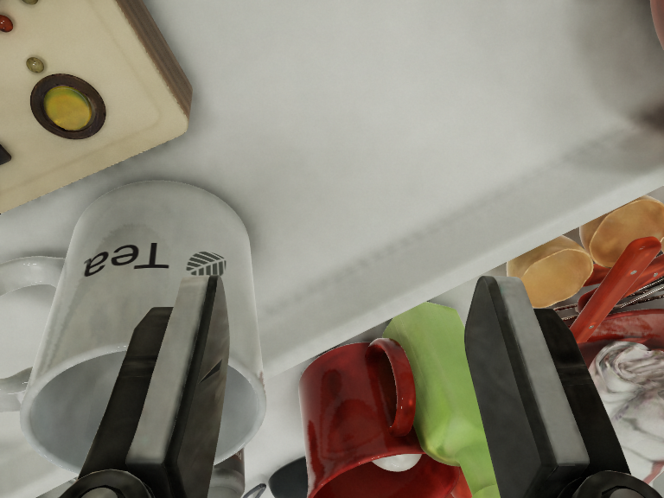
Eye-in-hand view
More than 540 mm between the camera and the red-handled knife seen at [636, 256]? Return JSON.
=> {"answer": false}
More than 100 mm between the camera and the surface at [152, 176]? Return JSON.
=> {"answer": true}
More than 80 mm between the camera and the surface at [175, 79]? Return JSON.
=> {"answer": true}
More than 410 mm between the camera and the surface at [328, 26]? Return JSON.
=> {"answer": false}
